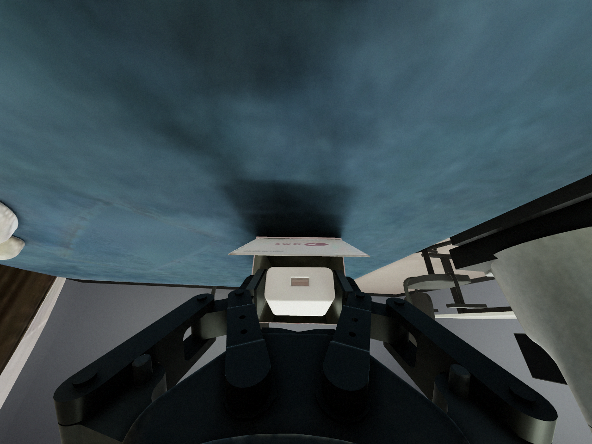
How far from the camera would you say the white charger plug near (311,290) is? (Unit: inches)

Around 5.5 in.

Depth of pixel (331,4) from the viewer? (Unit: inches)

Around 2.5 in.

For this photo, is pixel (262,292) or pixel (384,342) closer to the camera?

Pixel (384,342).

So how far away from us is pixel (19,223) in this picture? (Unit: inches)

Around 8.4 in.

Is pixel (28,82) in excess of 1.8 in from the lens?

Yes.

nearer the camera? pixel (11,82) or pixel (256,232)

Pixel (11,82).

